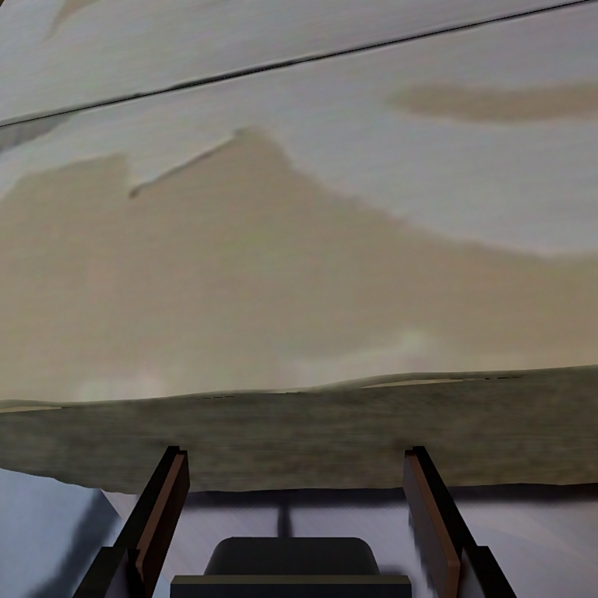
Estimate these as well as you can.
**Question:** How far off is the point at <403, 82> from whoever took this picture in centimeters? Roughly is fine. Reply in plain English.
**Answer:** The point at <403, 82> lies at roughly 13cm from the camera.

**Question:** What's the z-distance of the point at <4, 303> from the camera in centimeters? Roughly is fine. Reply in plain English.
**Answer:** The point at <4, 303> has a depth from the camera of 13cm.

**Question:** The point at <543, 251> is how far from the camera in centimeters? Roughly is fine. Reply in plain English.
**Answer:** The distance between the camera and the point at <543, 251> comes out to 10cm.

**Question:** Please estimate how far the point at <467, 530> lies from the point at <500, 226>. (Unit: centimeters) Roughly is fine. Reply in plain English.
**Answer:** The actual distance between the point at <467, 530> and the point at <500, 226> is close to 8cm.

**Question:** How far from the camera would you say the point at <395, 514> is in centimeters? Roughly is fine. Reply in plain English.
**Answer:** From the lens, the point at <395, 514> is about 27cm away.

